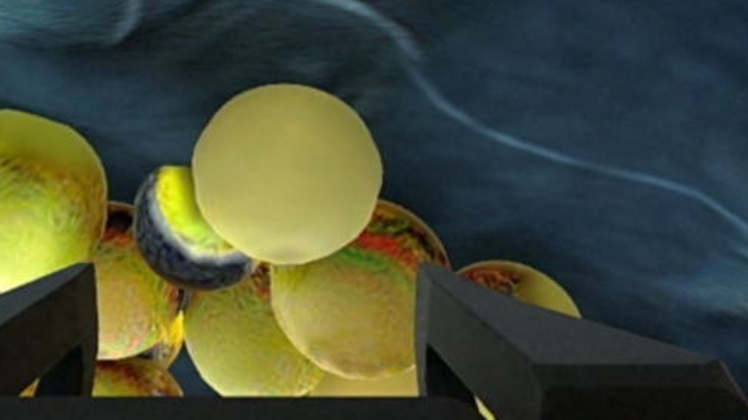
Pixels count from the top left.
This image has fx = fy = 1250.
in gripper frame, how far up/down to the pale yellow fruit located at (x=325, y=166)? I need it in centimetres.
up 1.8 centimetres

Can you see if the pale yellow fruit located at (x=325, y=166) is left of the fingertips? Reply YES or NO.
NO

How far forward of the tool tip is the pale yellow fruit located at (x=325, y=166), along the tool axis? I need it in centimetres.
1.1 centimetres

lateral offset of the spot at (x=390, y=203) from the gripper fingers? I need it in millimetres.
right 25 millimetres

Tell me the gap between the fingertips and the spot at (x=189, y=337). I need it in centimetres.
6.9 centimetres

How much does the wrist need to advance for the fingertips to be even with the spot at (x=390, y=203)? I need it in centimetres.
4.5 centimetres

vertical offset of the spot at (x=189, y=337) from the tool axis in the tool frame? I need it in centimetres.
down 4.0 centimetres

